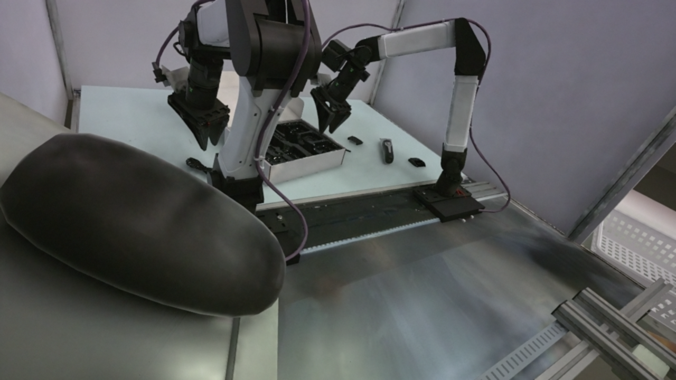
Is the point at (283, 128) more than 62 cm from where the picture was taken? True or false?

True.

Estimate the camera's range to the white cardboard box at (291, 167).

Approximately 81.9 cm.

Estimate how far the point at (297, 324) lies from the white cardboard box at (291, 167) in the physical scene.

Approximately 41.7 cm.

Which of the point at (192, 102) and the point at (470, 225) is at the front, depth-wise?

The point at (192, 102).

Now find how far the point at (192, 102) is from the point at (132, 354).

Approximately 61.7 cm.

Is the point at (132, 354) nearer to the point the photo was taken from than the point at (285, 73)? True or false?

True.

